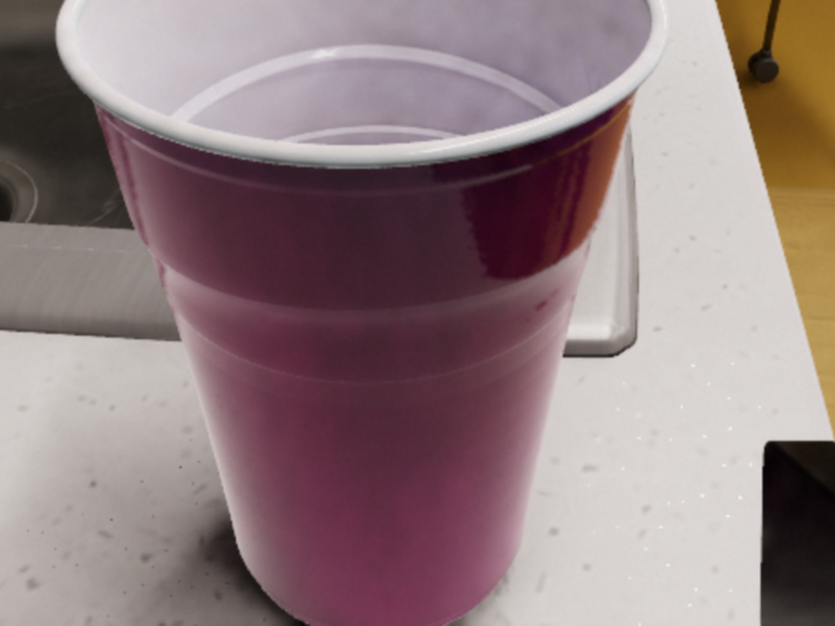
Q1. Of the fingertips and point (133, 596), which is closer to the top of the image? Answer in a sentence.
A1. The fingertips are closer to the top edge than point (133, 596).

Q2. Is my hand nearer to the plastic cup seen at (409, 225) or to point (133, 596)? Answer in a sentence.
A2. Given the plastic cup seen at (409, 225) and point (133, 596), the closer one to the gripper is the plastic cup seen at (409, 225).

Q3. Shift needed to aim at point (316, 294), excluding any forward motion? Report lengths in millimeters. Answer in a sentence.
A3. For a straight-on approach to point (316, 294), shift the end effector 8 millimeters left and 20 millimeters up.

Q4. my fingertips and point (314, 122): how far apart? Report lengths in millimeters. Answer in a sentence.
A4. Measured from the fingertips, point (314, 122) is 105 millimeters away.

